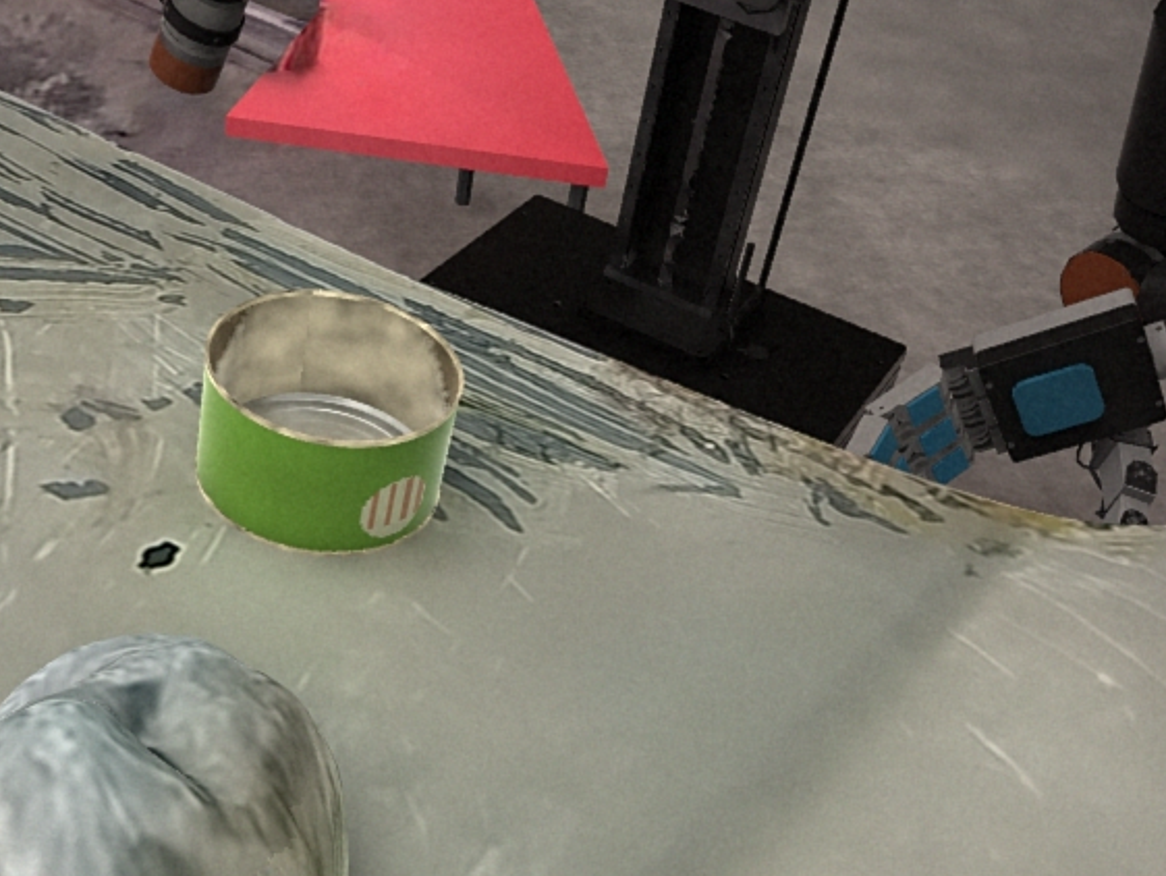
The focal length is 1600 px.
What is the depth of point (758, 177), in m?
1.715
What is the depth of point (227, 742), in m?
0.455
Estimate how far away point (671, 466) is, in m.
0.700
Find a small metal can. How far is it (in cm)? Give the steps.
Position in the image: (283, 466)
Edge pixels: (201, 411), (451, 435)
Size in pixels = √((451 − 201)² + (435 − 411)²) = 251 px
Actual size ≈ 9.6 cm
Depth = focal length × actual size / size in pixels = 1600 × 9.6 / 251 = 61.2 cm
